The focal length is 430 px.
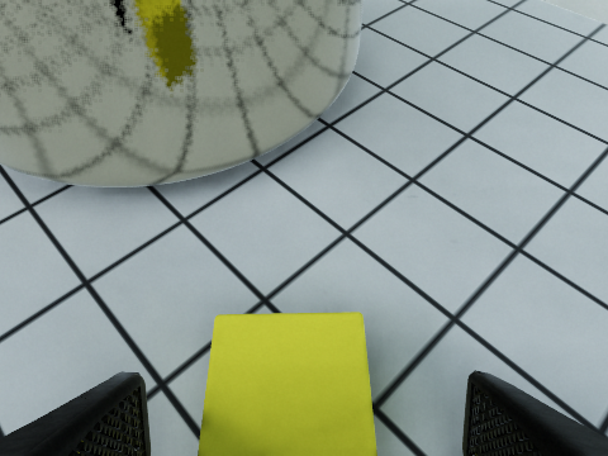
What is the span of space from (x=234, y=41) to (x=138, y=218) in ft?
0.244

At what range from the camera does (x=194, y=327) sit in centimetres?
13.6

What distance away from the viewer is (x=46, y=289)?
0.144 m

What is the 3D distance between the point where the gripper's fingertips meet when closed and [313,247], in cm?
6.7

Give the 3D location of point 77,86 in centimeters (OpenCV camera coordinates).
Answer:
(-6.5, -4.1, 12.6)

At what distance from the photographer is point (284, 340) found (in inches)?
3.81

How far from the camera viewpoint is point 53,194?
17.0 cm

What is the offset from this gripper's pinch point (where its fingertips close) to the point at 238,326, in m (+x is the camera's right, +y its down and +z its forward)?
(-0.015, -0.017, 0.005)

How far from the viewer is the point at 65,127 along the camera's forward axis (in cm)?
13.7

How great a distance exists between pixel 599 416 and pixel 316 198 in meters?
0.111

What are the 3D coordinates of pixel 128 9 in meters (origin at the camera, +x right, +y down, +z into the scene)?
(-0.045, -0.056, 0.111)

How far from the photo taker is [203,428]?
0.086 m

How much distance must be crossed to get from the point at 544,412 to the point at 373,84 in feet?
0.571

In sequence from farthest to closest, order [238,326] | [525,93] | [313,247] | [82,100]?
[525,93], [313,247], [82,100], [238,326]

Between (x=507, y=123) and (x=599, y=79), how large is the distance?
0.211 feet

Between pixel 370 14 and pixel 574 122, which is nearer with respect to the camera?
pixel 574 122

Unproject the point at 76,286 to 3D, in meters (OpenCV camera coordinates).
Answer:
(-0.076, 0.020, 0.145)

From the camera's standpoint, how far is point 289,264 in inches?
5.87

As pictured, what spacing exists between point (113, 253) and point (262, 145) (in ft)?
0.219

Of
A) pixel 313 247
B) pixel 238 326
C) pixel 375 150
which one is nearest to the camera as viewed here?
pixel 238 326

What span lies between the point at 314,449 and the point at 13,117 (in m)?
0.132

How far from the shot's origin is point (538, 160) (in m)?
0.178

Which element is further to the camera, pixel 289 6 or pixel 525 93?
pixel 525 93

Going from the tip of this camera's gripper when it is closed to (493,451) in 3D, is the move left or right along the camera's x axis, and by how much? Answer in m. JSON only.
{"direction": "right", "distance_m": 0.035}

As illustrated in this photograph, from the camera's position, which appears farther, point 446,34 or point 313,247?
point 446,34

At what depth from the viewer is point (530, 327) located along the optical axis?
0.134 m
